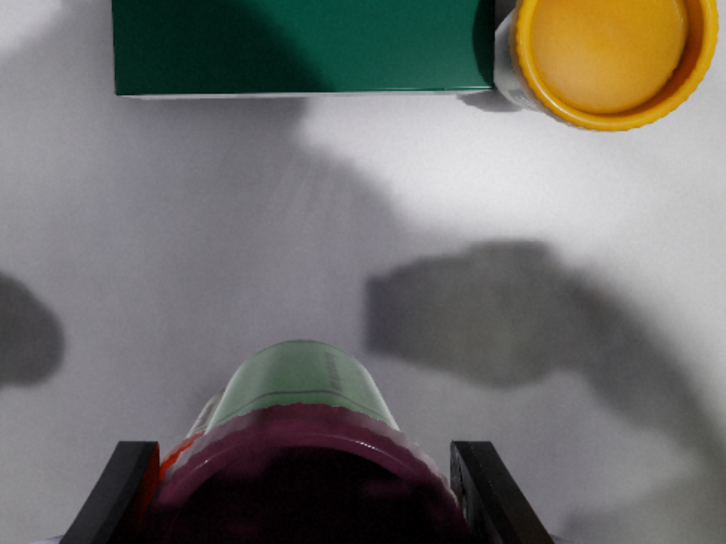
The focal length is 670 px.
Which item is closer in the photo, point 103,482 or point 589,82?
point 103,482

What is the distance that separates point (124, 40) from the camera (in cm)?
18.3

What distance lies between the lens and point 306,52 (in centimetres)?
18.9

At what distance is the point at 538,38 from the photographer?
17.7cm

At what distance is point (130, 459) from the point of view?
0.369 ft

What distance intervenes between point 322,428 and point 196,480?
0.77 inches

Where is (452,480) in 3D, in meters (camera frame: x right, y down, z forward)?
(0.015, 0.037, 0.128)

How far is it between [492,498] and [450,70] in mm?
126

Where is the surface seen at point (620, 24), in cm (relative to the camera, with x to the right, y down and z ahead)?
(6.7, -6.6, 17.8)

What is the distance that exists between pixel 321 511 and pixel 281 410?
0.062ft

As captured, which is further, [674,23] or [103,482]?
[674,23]

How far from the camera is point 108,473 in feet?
0.355

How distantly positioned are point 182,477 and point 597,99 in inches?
5.68

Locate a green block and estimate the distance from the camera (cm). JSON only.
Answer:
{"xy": [157, 40], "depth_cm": 18.4}

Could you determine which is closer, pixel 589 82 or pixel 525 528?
pixel 525 528

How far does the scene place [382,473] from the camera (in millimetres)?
107

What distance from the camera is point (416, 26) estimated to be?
19.0cm

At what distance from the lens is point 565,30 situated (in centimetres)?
17.7
